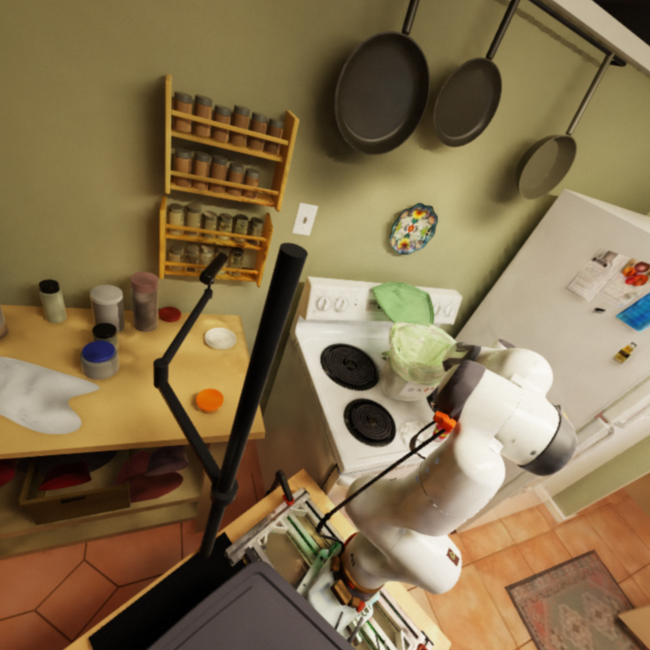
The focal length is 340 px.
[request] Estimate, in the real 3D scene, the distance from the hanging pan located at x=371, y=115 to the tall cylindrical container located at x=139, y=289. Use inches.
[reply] 33.8 inches
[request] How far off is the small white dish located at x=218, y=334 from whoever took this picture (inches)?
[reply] 49.1 inches
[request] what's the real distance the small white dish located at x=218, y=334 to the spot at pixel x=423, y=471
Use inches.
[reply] 35.7 inches
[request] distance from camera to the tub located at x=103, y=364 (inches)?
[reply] 37.4 inches
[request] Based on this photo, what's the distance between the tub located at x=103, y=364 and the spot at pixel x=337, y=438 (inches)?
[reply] 27.7 inches
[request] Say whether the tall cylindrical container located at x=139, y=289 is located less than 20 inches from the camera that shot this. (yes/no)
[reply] no
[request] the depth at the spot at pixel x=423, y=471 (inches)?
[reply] 22.0 inches
